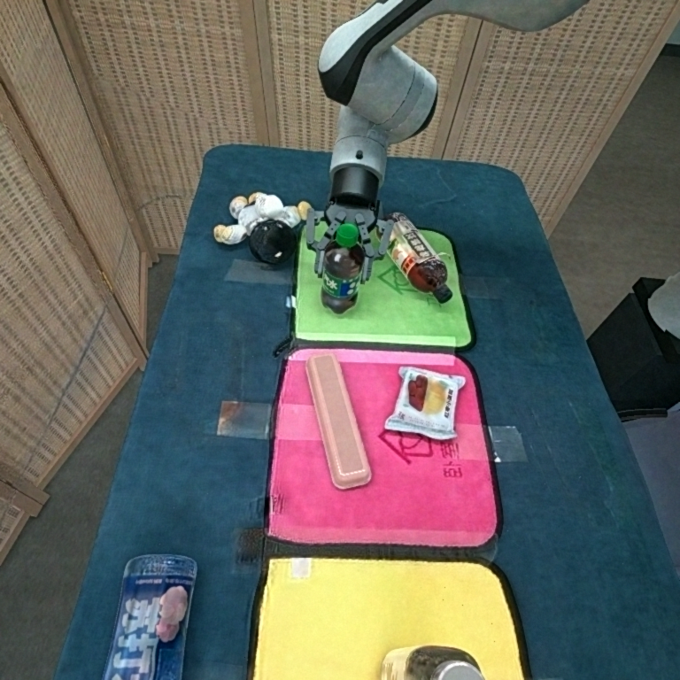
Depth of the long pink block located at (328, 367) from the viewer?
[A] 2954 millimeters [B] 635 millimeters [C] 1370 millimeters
[B]
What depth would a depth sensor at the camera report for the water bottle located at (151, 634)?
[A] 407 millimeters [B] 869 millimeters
[A]
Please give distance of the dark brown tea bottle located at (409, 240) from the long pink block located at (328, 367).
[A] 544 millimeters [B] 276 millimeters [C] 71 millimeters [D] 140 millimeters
[B]
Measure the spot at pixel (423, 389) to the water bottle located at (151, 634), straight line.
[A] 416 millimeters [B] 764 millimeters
[A]
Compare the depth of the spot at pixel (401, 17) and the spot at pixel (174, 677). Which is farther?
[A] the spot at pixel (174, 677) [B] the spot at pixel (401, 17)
[B]
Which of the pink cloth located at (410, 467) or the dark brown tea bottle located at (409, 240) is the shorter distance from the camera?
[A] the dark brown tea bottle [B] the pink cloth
[B]
